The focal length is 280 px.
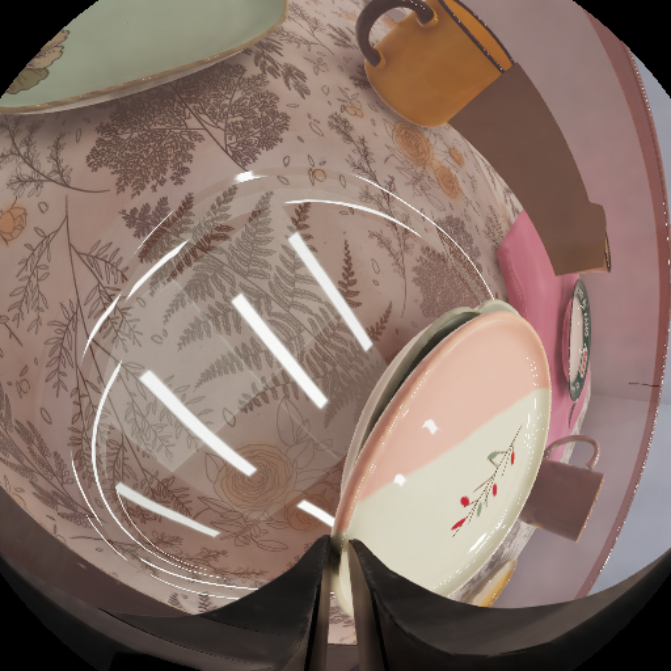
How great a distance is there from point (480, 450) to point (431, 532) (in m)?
0.058

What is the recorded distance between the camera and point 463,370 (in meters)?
0.131

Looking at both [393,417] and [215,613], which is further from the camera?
[393,417]

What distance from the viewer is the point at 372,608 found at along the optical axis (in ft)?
0.134

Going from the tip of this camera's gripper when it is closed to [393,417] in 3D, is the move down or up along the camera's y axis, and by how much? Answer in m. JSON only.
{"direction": "up", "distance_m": 0.050}

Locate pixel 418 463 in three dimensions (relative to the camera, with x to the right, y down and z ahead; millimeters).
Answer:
(39, 60, 119)

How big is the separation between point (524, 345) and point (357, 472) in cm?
14.6

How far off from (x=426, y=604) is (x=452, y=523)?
141 mm

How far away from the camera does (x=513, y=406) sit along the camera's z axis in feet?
0.546

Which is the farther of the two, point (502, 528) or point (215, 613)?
point (502, 528)

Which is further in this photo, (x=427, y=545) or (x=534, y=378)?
(x=534, y=378)

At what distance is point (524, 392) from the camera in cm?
17.4

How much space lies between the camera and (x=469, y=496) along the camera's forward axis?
0.148m

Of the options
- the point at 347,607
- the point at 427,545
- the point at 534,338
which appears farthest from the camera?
the point at 534,338

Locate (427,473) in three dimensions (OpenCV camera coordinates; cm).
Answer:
(4.6, 6.9, 12.4)

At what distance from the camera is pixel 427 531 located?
0.426 feet

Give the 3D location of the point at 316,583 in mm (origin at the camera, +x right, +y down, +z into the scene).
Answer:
(-4, 57, 48)

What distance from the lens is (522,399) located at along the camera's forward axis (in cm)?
17.3

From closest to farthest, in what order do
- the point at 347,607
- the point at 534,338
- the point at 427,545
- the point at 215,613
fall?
the point at 215,613
the point at 347,607
the point at 427,545
the point at 534,338

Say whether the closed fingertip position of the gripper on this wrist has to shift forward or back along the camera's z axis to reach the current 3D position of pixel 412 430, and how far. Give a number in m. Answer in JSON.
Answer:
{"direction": "forward", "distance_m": 0.022}

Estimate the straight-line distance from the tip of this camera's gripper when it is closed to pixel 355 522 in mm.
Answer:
10

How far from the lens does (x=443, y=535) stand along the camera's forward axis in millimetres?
139

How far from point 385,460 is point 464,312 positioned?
0.275ft

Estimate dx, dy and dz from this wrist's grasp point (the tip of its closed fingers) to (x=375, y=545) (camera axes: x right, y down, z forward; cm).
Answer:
(1.8, 2.4, 1.7)

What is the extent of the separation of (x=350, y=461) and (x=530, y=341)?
0.460 feet

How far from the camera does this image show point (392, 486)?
0.112 metres
